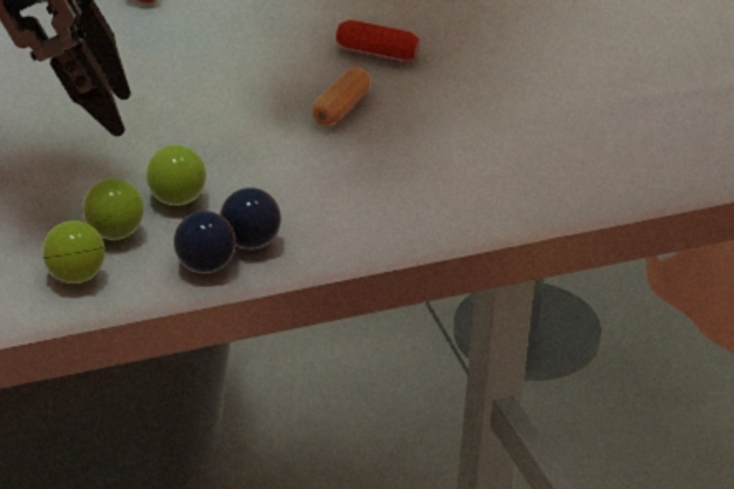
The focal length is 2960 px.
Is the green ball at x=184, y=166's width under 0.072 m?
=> yes
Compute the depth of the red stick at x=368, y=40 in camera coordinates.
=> 1.81 m
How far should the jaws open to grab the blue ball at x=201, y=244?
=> 0.03 m
